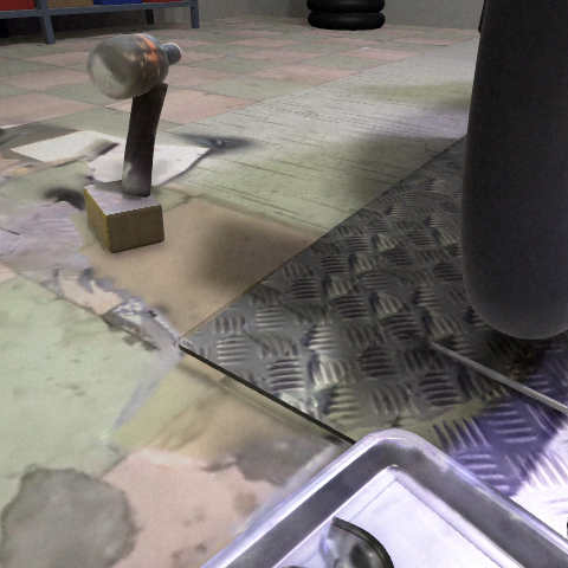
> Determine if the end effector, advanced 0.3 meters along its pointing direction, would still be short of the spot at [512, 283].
no
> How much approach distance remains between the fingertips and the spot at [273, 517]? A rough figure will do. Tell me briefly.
0.22 meters from the fingertips.
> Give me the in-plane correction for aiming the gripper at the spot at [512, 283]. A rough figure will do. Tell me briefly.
Move the gripper 0.15 meters to the right and 0.05 meters up.
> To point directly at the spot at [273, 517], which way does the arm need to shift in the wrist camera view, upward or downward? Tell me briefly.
Looks like down.
